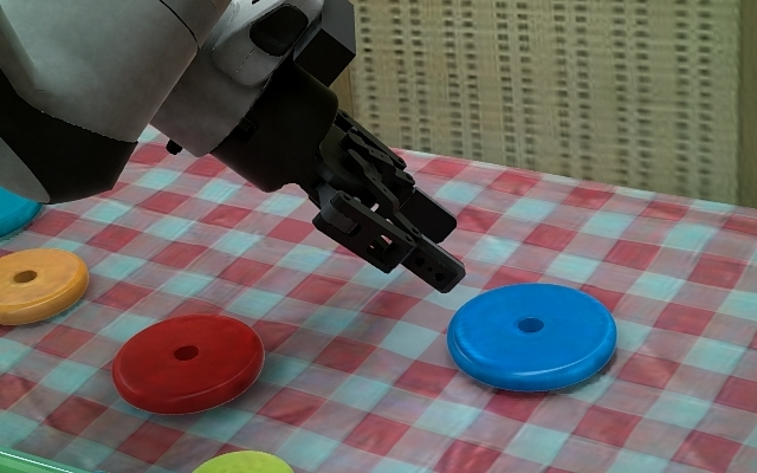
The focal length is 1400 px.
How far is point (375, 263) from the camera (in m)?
0.820
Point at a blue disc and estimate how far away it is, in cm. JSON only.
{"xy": [523, 326], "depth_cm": 90.0}
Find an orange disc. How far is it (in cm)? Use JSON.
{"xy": [24, 279], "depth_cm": 101.1}
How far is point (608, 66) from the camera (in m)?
1.334
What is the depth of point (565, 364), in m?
0.850
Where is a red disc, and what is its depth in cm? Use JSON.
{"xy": [180, 354], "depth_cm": 90.7}
